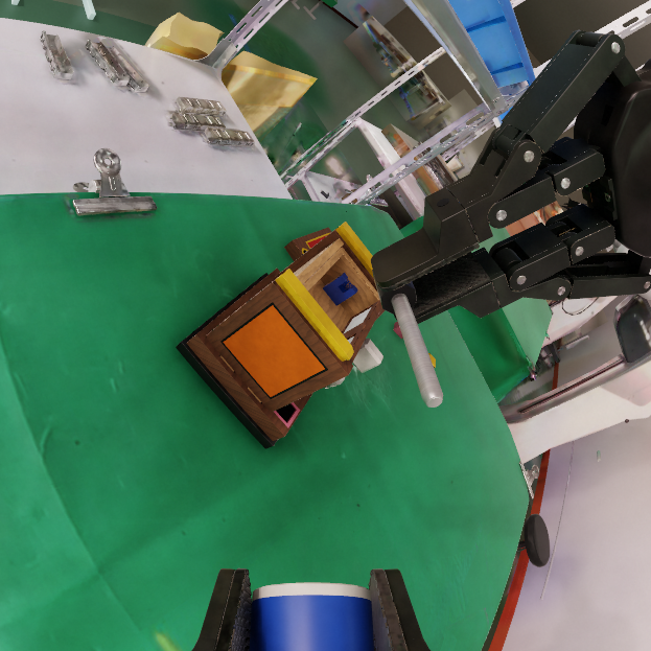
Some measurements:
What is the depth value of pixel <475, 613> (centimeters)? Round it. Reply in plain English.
Estimated at 39 cm.
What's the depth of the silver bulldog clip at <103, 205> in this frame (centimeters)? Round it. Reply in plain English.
About 28 cm.
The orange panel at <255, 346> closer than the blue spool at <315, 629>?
No
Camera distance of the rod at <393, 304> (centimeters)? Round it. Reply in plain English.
The rod at <393, 304> sits about 15 cm away.
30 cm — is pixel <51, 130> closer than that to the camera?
No
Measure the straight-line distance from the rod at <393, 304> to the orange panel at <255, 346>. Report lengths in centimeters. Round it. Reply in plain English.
Roughly 13 cm.
